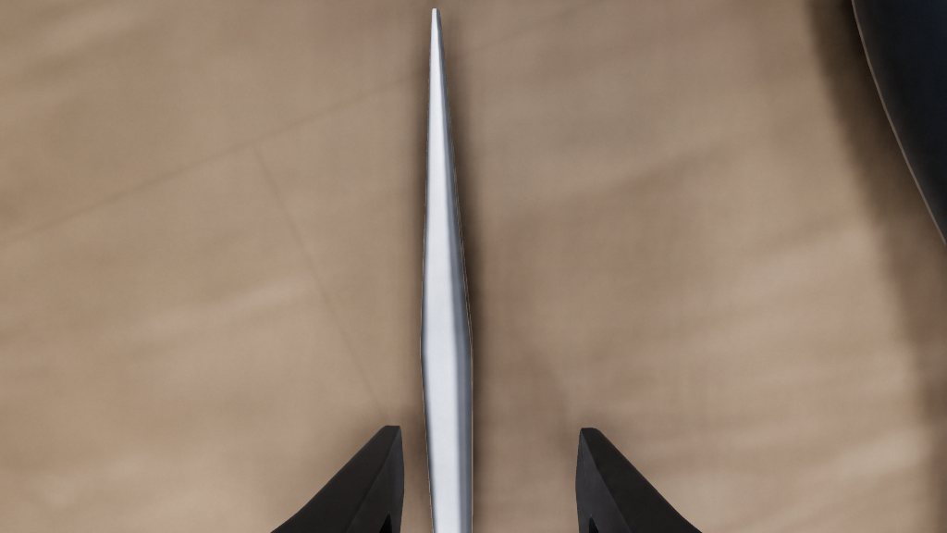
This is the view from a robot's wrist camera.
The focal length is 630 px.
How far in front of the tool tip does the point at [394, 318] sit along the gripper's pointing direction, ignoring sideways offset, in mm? 12 mm from the fingertips.
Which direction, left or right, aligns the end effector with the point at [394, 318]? Hmm, left.
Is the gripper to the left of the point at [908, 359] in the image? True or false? true
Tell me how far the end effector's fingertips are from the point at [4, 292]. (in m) The point at [4, 292] is 0.094 m away.
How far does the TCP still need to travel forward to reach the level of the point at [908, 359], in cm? The point at [908, 359] is 1.1 cm ahead.
